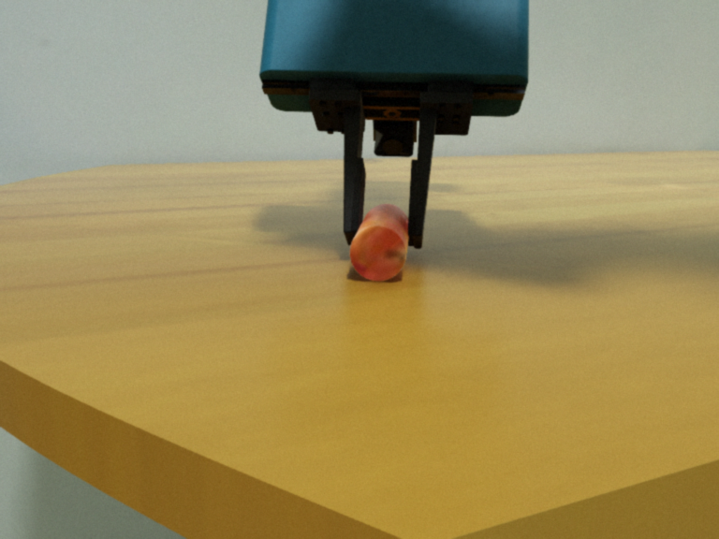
The spot at pixel (3, 336) appears at a camera distance of 0.24 metres.
The range from the camera to the spot at pixel (632, 238) is 0.43 metres.
The z-distance from the camera to the spot at pixel (672, 257) is 0.38 metres.
As the crow flies, the spot at pixel (93, 349) to the candle @ (375, 246) is 0.13 metres.
The spot at pixel (298, 502) appears at a camera distance of 0.14 metres.
